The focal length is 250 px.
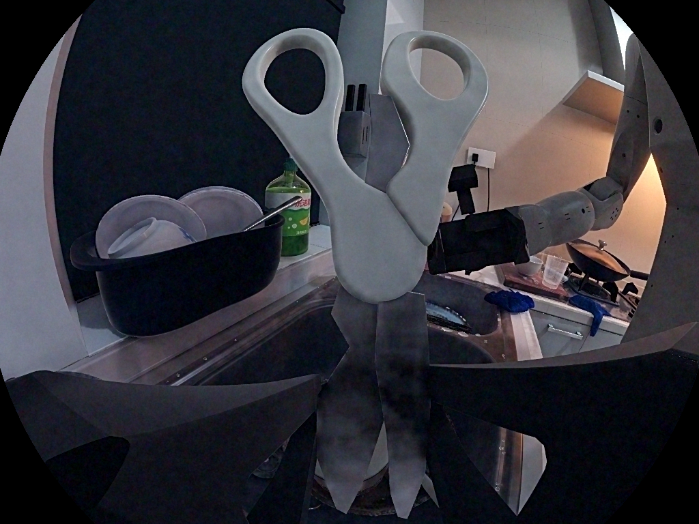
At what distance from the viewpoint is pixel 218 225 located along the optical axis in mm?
448

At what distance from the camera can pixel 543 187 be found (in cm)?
93.6

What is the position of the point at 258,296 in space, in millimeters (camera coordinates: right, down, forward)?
(-176, 67, 463)

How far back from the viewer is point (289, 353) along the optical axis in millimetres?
452

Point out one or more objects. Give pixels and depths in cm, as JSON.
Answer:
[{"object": "black dish container", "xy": [193, 284], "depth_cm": 26.8}, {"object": "wok", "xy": [592, 267], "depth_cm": 62.5}, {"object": "light grey scissors", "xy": [396, 227], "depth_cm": 6.5}, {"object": "clear cups", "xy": [554, 275], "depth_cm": 62.4}, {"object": "blue cloth", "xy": [501, 297], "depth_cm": 57.0}]

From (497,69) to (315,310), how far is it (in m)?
1.40

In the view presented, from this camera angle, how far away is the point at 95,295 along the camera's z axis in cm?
29.4

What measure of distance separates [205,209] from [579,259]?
1182 millimetres

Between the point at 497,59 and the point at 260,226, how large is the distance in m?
1.39

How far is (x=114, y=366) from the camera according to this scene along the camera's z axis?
8.29 inches

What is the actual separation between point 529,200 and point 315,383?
52.42 inches

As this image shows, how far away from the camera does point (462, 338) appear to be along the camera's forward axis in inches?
17.28

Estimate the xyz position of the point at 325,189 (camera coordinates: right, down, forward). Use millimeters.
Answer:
(-6, -20, 67)

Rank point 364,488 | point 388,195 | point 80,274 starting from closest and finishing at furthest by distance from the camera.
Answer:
1. point 388,195
2. point 364,488
3. point 80,274

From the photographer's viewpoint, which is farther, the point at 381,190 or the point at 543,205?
the point at 543,205

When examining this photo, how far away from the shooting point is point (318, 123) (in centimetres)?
7.1

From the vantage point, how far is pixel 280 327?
0.43 metres

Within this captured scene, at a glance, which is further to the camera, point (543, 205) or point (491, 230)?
point (543, 205)
